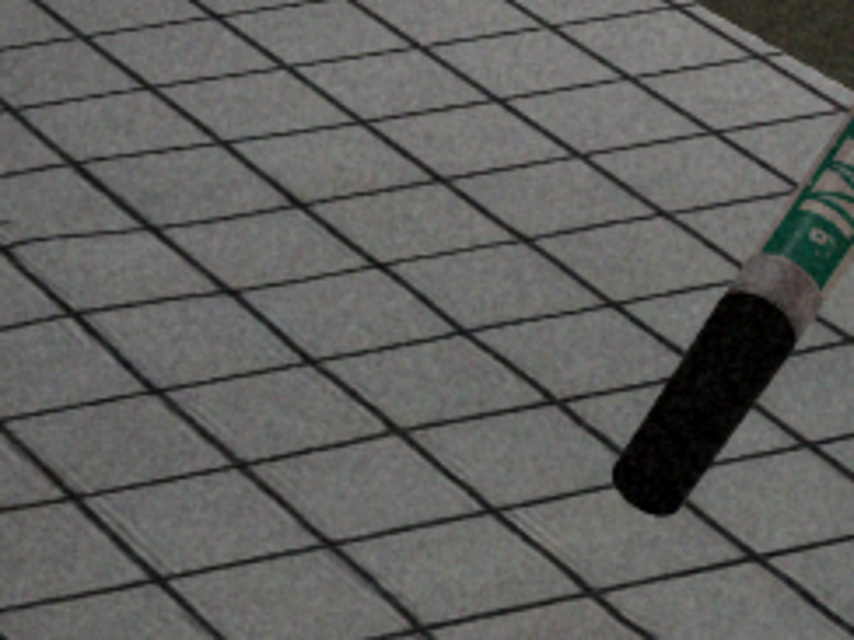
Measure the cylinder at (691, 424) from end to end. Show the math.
Actual span ≈ 4.6 cm
Endpoints: (637, 510), (771, 300)
Span in the image = √((771 - 637)² + (510 - 300)²) = 249 px
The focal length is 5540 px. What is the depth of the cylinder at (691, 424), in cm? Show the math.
Depth = focal length · actual span / span in the image = 5540 · 4.6 / 249 = 102.3 cm
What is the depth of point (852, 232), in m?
1.000
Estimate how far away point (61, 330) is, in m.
1.287
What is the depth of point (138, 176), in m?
1.388
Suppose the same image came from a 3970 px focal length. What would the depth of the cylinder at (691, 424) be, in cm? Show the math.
Depth = focal length · actual span / span in the image = 3970 · 4.6 / 249 = 73.3 cm
